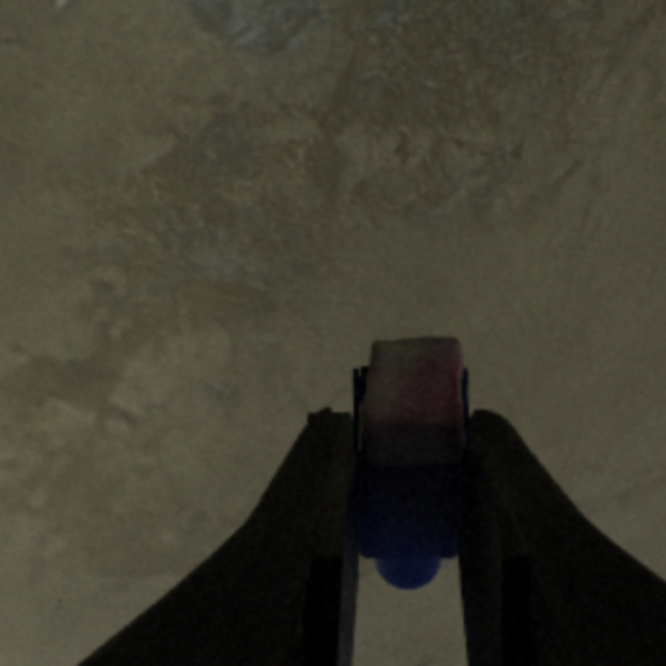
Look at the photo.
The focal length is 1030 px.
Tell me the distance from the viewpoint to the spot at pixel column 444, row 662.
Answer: 0.52 m
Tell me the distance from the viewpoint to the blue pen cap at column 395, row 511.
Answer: 0.12 m
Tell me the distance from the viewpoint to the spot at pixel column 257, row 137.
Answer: 0.23 m
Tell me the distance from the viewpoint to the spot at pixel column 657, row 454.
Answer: 0.40 m
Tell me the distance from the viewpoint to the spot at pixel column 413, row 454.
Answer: 0.11 m
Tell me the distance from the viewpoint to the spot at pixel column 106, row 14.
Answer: 0.20 m
